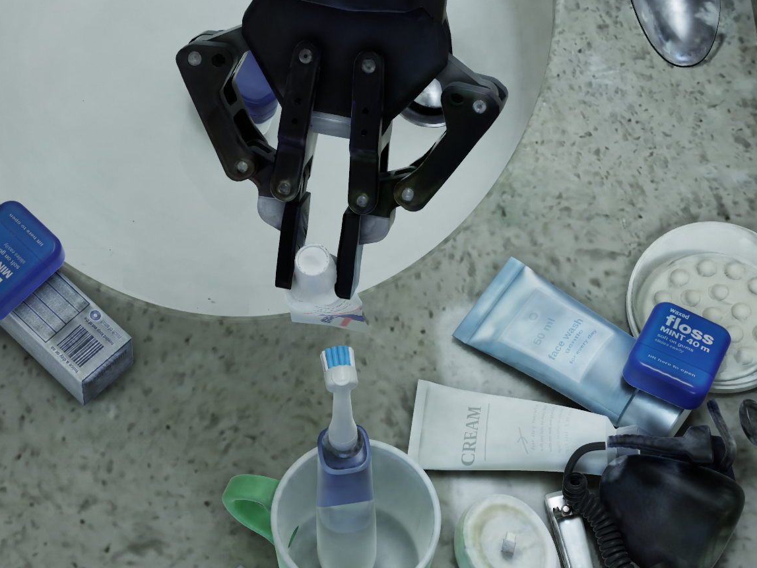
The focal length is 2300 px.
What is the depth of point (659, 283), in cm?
116.6
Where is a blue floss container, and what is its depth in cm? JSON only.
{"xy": [672, 346], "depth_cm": 111.9}
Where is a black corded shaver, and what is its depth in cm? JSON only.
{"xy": [678, 510], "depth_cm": 108.4}
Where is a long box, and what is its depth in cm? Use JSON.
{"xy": [51, 329], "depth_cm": 112.9}
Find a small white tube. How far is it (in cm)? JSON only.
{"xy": [336, 312], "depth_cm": 97.1}
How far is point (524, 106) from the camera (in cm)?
136.9
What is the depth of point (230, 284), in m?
1.297
